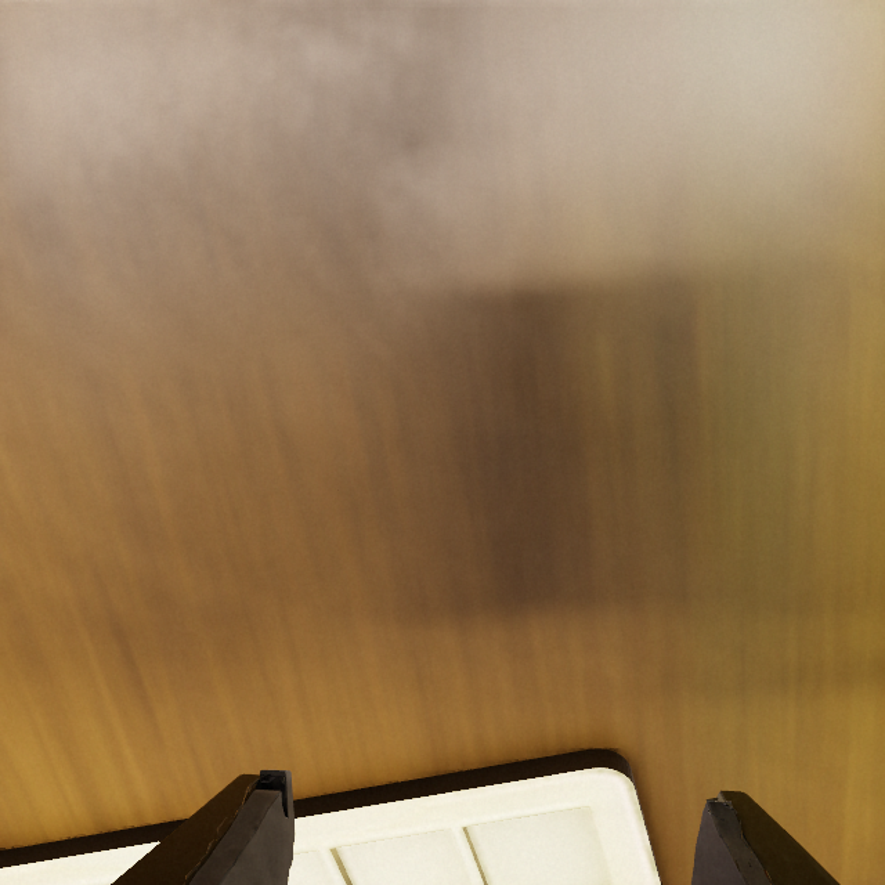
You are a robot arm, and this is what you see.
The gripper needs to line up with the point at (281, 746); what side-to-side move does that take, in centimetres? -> 4.4cm to the left
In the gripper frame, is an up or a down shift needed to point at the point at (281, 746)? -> down
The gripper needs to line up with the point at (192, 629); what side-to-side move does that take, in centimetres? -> 5.9cm to the left
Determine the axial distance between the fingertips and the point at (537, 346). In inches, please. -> roughly 3.0in
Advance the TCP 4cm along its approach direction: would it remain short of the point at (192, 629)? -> yes
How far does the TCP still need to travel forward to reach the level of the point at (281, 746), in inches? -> roughly 3.1in
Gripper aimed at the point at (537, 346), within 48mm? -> yes
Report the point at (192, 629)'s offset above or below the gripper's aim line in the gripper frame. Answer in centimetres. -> 3.3cm down
